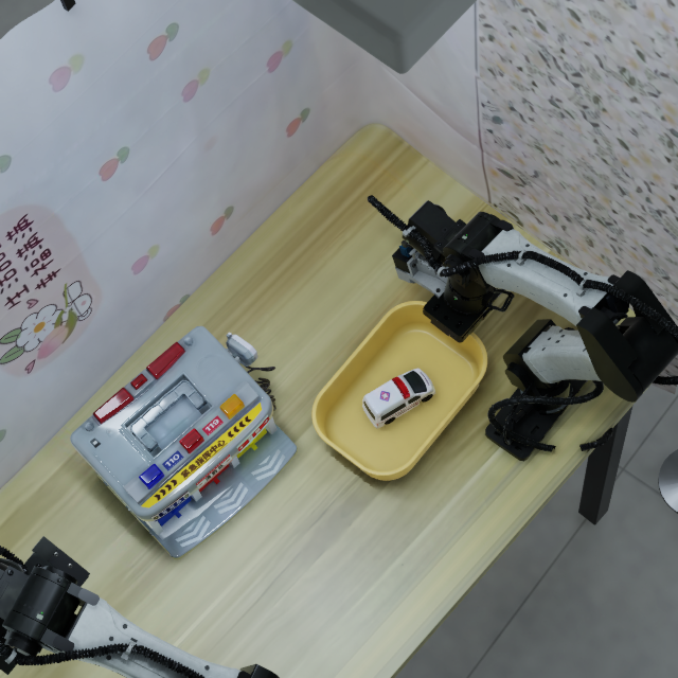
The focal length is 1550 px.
> So how far away from us is the white toy ambulance at <410, 387> in this picture, in metres? Reply in plain English.
About 2.11 meters from the camera.
> So how far away from us is the toy garage at <213, 435> in this picture, in metres? Reply in plain English.
About 2.02 meters from the camera.
> So how far away from us is the spot at pixel <515, 476> in this picture, in metres? Reply in plain English.
About 2.09 meters from the camera.
> So how far away from us is the spot at pixel <552, 422> in this picture, in metres? Reply in plain English.
About 2.11 meters from the camera.
> So how far away from us is the white toy radio handset at <238, 349> in this picture, in metres? Reply in plain English.
About 2.06 meters from the camera.
> So how far away from us is the spot at pixel <300, 489> in this picture, in metres? Reply in plain English.
About 2.11 meters from the camera.
> Report the depth value at the spot at pixel <353, 342>. (Unit: metres) Reply in plain English.
About 2.20 meters from the camera.
